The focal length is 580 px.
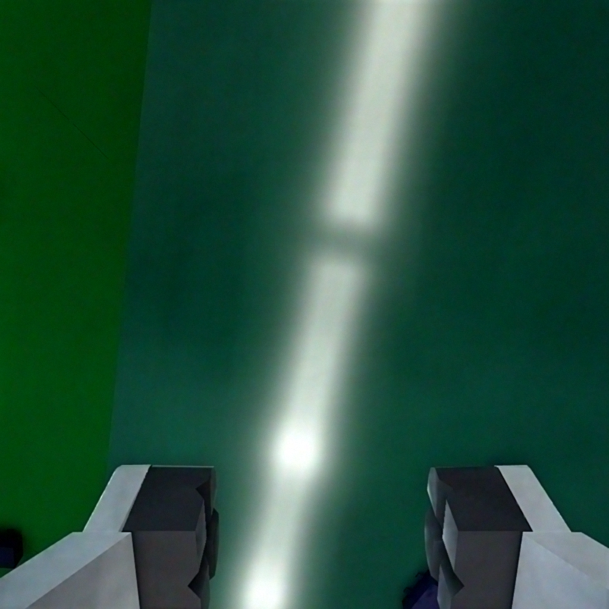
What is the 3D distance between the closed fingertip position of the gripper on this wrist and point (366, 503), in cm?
4.1

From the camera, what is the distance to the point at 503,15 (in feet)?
0.334

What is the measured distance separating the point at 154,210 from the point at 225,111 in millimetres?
23

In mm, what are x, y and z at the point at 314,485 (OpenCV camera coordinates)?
(2, 41, 131)

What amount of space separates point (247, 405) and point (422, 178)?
59mm

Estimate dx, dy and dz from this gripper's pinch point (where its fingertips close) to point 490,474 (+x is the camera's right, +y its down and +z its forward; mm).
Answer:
(25, -6, -9)

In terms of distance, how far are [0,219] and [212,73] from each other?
0.052 m

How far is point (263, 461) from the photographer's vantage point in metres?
0.129

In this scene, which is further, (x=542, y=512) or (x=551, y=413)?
(x=551, y=413)

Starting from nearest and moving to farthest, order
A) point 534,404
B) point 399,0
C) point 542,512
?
point 542,512, point 399,0, point 534,404

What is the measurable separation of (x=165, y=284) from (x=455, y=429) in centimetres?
6.9

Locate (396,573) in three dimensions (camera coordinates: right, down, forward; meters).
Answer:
(0.022, 0.064, 0.138)

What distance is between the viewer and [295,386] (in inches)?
4.86

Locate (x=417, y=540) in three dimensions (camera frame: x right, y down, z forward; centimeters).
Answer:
(2.6, 5.5, 13.6)

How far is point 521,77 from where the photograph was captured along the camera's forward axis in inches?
4.13

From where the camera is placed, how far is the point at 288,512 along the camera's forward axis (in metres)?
0.133

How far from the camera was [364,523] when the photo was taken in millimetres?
134

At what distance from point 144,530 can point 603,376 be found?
9.7 cm

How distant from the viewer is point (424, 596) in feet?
0.442

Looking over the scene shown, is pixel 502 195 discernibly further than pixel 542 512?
Yes

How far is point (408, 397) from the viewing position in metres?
0.124

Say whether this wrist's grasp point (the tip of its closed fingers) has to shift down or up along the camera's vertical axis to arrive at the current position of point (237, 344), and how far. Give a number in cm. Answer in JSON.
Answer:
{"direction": "up", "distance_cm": 2.3}

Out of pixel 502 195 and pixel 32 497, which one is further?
pixel 32 497

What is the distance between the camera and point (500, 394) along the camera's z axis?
0.407 ft

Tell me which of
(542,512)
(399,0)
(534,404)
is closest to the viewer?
(542,512)

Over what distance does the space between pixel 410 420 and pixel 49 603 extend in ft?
0.263

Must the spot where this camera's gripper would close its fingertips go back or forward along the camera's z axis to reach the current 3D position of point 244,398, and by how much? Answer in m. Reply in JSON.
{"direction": "forward", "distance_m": 0.029}
